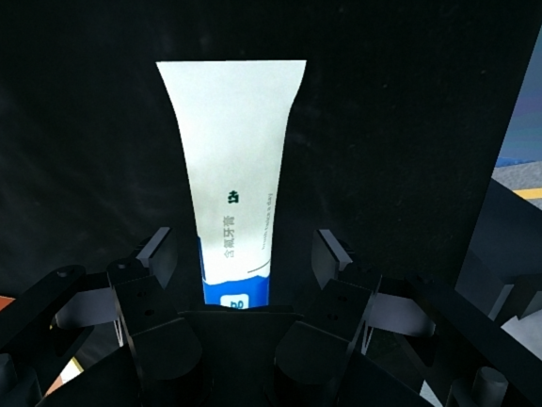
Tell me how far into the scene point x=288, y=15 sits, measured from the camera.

0.192 m

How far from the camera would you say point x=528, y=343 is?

0.344 m

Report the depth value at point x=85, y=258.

0.292 m

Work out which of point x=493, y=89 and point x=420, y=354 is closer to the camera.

point x=420, y=354

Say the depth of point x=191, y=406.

0.052 m

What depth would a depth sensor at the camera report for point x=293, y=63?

0.113 m

